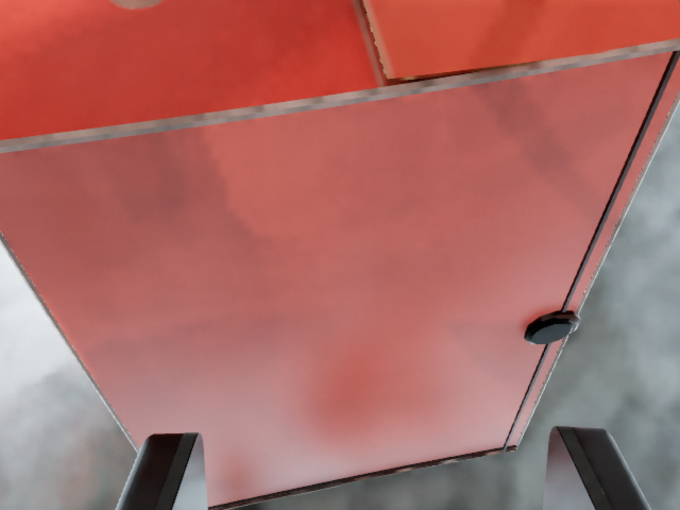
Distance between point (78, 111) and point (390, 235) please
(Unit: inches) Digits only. 2.2
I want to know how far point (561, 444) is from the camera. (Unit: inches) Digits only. 3.9
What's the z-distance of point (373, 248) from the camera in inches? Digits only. 5.7
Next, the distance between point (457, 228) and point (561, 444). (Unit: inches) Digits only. 2.1
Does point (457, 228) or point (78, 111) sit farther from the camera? point (457, 228)
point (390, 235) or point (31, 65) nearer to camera point (31, 65)
